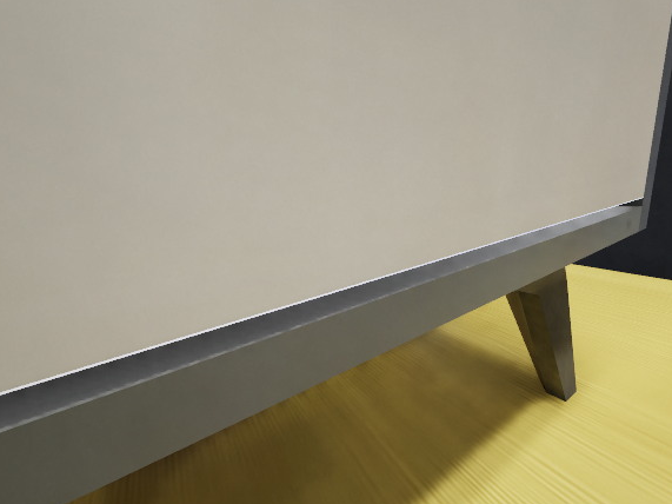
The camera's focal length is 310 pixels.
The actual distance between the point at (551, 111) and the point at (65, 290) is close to 5.4 inches.
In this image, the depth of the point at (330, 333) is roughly 2.6 inches.
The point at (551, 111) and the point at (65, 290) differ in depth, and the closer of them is the point at (65, 290).
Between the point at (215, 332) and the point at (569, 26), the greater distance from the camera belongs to the point at (569, 26).
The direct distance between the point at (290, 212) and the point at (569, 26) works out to 4.6 inches.
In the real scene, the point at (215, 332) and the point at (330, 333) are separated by 0.9 inches, point to point.
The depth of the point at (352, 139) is 2.5 inches.
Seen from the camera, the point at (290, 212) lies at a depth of 2.2 inches.
